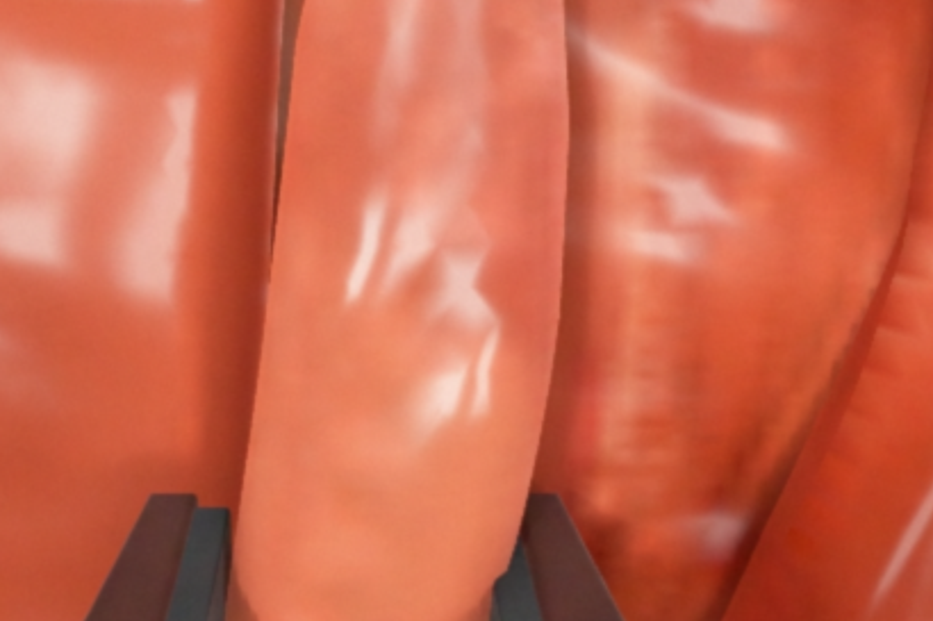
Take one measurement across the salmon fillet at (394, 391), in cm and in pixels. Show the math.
Real size ≈ 2.2 cm
Edges: (259, 375), (543, 410)
Size in the image = √((543 − 259)² + (410 − 375)²) = 286 px
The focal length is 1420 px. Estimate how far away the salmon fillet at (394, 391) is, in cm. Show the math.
Distance = focal length × real size / size in the image = 1420 × 2.2 / 286 = 10.9 cm
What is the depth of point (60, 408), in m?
0.14
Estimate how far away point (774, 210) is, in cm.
12.2
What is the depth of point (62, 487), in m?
0.14
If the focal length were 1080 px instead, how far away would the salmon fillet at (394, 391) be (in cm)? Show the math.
Distance = focal length × real size / size in the image = 1080 × 2.2 / 286 = 8.3 cm
